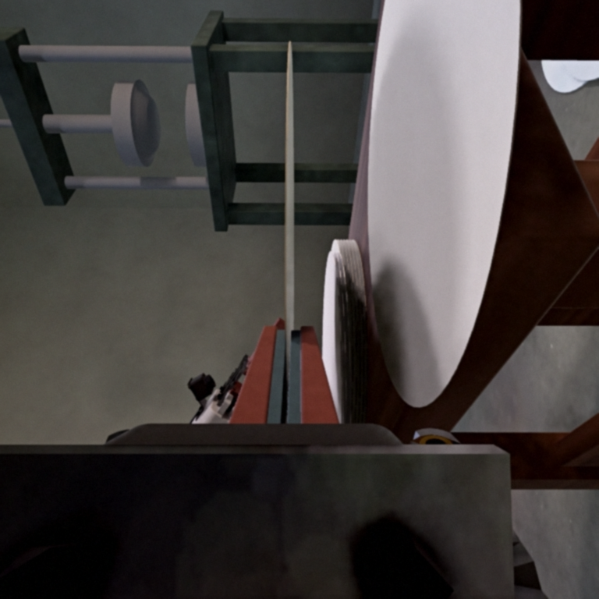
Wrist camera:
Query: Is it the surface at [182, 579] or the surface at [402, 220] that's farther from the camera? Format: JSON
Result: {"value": "surface at [402, 220]"}
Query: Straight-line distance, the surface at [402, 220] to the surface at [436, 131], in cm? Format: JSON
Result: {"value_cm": 5.3}
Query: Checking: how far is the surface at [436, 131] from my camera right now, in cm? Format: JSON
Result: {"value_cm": 15.7}
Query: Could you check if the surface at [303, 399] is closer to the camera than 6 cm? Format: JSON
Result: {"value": false}
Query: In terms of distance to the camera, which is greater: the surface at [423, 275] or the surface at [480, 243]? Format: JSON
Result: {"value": "surface at [423, 275]"}
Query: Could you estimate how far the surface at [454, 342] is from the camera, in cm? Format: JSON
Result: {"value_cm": 13.8}
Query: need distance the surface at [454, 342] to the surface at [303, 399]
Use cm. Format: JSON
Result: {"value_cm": 5.1}
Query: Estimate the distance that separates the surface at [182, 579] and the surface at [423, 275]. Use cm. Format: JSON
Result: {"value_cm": 15.8}
